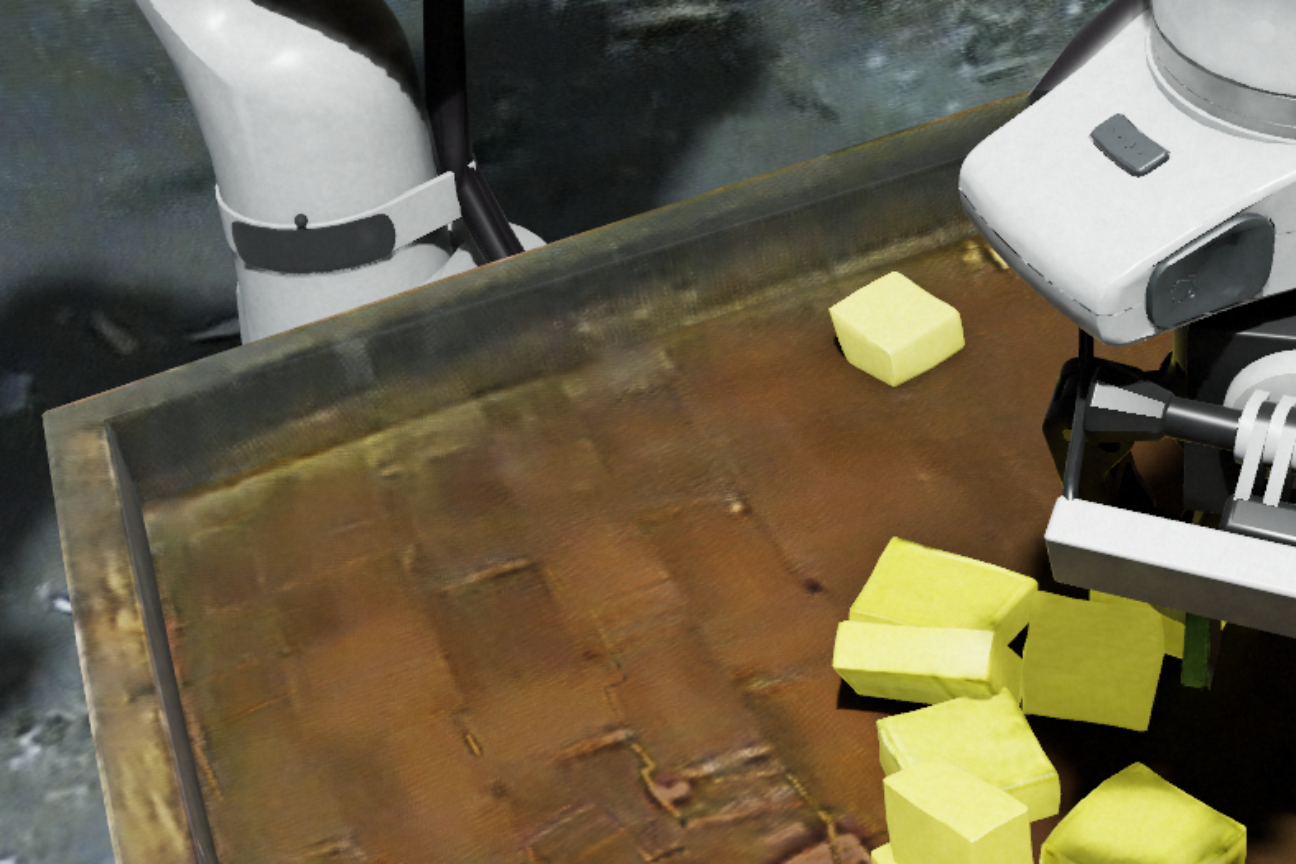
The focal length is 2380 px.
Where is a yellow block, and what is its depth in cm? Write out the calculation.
Pixel: (1061, 678)
Edges: (1023, 650), (1160, 671)
Size in the image = √((1160 − 1023)² + (671 − 650)²) = 139 px
True size ≈ 4.4 cm
Depth = focal length × true size ÷ size in the image = 2380 × 4.4 ÷ 139 = 75.3 cm
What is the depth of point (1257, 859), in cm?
69.8
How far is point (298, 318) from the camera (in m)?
1.193
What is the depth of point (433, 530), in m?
0.895
